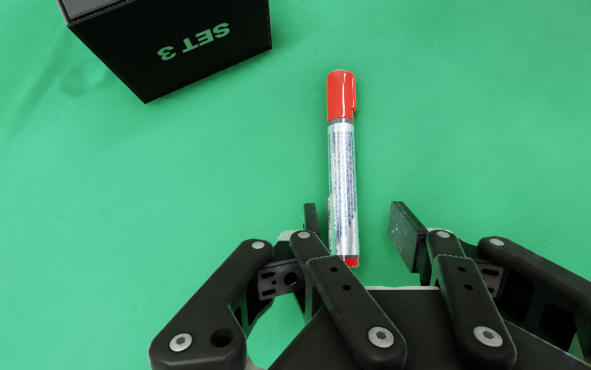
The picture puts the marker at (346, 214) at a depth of eighteen centimetres.
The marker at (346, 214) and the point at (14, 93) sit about twenty-four centimetres from each other.
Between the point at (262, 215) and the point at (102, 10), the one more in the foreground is the point at (102, 10).
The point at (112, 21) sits fourteen centimetres from the camera.
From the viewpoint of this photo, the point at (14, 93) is twenty-one centimetres away.
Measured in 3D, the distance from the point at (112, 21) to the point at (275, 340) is nineteen centimetres.
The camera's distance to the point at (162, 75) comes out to nineteen centimetres.
